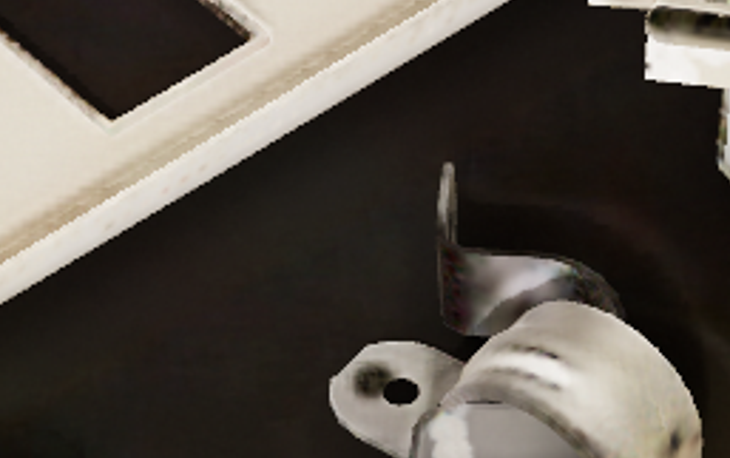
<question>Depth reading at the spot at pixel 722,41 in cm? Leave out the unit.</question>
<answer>52.6</answer>
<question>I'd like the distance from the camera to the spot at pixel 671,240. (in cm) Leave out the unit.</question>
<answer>59.1</answer>
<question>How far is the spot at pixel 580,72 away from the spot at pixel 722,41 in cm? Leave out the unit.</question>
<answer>8.5</answer>
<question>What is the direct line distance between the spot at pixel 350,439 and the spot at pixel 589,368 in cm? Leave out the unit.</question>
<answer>3.4</answer>
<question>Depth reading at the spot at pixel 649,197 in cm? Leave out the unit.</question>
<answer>59.6</answer>
